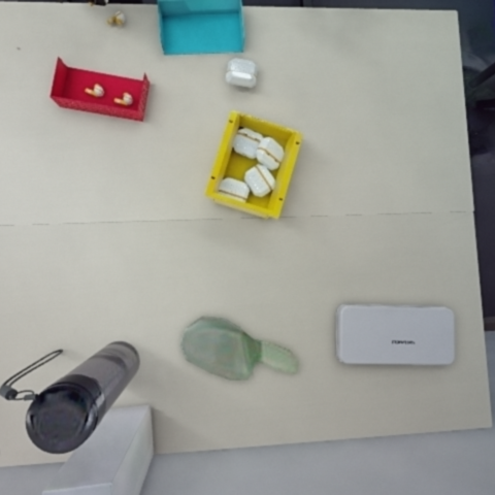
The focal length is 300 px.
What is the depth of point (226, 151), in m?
0.469
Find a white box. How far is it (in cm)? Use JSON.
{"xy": [435, 331], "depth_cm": 52.9}
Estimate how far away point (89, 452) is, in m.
0.386
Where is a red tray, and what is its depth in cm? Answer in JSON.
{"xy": [70, 87], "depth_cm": 52.8}
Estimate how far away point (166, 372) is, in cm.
51.5
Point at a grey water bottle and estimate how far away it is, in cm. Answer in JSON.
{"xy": [125, 365], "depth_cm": 44.0}
